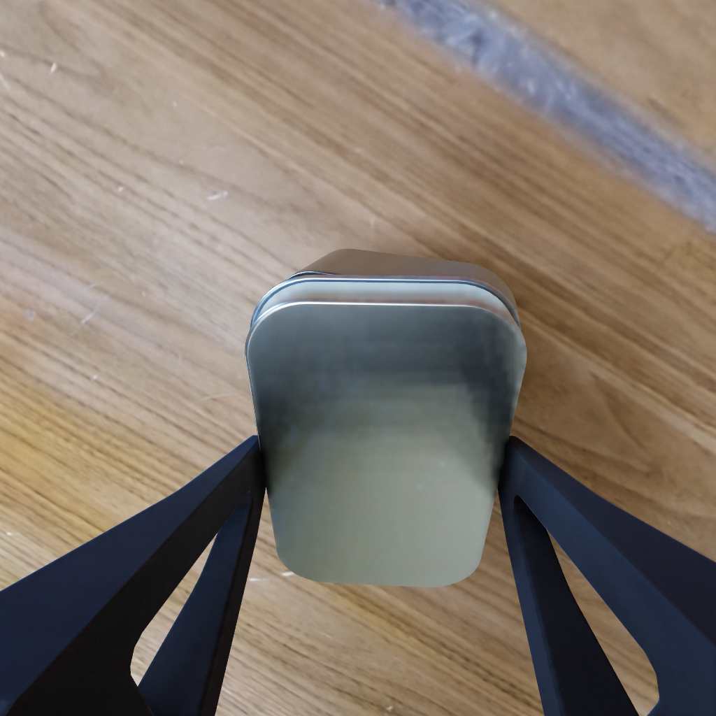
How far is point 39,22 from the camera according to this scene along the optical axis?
17.1 centimetres

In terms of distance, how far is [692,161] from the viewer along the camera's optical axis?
0.163 m

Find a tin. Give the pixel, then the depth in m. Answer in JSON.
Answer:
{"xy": [394, 361], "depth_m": 0.089}

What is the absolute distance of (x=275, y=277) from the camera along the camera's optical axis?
184 millimetres

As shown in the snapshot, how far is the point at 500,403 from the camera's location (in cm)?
9.3

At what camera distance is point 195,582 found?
0.218 metres

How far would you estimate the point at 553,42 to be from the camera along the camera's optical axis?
0.522 feet

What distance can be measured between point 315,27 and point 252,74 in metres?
0.030

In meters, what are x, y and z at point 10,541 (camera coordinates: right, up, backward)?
(-0.183, -0.096, -0.221)

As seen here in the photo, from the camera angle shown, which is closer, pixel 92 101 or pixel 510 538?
pixel 510 538

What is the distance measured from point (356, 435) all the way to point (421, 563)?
5.2 cm

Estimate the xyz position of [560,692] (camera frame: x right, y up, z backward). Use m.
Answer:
(0.038, -0.062, -0.078)

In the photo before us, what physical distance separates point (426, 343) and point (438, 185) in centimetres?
11.0

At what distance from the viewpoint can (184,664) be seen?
0.277 feet

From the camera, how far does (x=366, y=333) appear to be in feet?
0.283

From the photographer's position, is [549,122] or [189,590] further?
[189,590]

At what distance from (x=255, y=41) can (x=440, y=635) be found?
0.281 m
